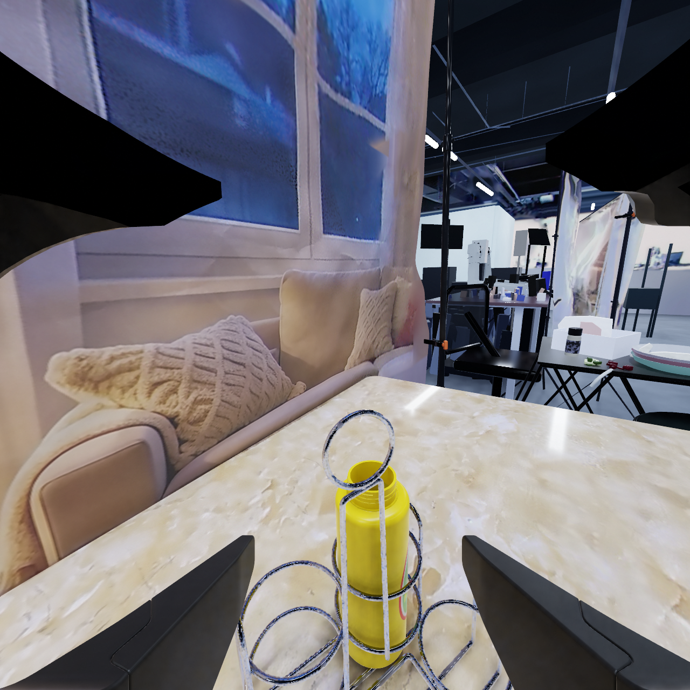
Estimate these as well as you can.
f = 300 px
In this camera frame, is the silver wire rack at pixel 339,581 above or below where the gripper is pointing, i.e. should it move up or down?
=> Head down to aim at the silver wire rack.
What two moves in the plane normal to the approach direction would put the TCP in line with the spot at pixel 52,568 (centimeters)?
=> The offset is 26.8 cm left and 13.2 cm down.
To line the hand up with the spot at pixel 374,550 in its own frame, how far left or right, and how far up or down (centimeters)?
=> The alignment correction needed for the spot at pixel 374,550 in the gripper's frame is 1.2 cm right and 4.8 cm down.
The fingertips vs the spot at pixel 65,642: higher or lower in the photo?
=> In the photo, the fingertips appear higher than the spot at pixel 65,642.
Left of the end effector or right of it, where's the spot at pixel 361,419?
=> Right, judging by the image.
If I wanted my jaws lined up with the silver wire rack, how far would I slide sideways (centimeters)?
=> It's 0.7 cm left.
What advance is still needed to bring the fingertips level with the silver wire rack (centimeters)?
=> Around 8.1 cm forward.
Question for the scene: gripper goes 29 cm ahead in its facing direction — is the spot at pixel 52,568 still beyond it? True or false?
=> false
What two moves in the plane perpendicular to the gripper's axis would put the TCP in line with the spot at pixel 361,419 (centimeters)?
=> The alignment correction needed for the spot at pixel 361,419 in gripper coordinates is 2.5 cm right and 6.1 cm down.
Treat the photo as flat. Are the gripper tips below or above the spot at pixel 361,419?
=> In the photo, the gripper tips are below the spot at pixel 361,419.
